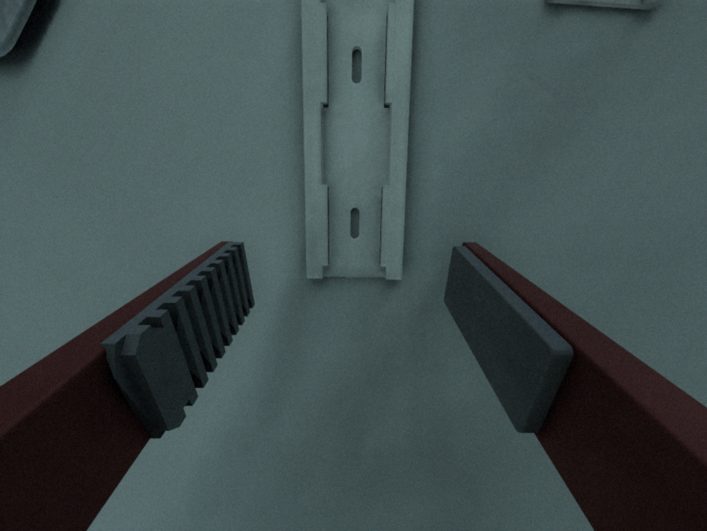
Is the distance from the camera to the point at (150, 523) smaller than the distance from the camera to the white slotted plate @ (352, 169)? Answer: no
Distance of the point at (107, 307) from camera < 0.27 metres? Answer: yes
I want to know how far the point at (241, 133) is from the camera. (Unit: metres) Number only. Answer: 0.110
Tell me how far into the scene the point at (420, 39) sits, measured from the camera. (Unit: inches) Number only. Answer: 4.1
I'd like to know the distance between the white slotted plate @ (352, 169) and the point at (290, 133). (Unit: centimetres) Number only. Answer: 3.0
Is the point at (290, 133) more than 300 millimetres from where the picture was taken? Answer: no
